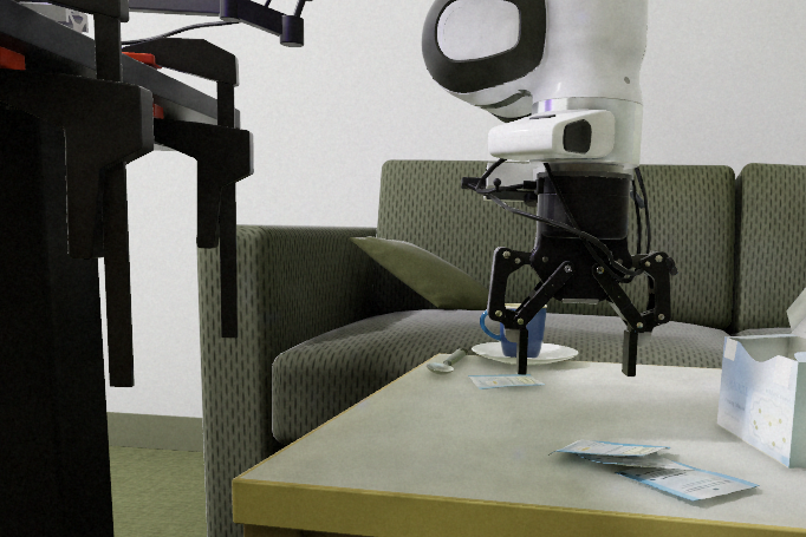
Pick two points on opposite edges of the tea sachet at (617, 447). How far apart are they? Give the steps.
Physical size ≈ 8.3 cm
Edges: (565, 447), (667, 447)
Size in the image = 667 − 565 = 102 px
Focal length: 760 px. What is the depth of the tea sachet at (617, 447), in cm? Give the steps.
Distance from the camera = focal length × physical size / size in the image = 760 × 8.3 / 102 = 61.8 cm
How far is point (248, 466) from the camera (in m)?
1.219
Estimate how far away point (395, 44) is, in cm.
187.2
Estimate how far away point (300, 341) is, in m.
1.299
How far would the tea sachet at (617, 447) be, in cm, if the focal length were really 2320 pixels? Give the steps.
Distance from the camera = focal length × physical size / size in the image = 2320 × 8.3 / 102 = 188.8 cm
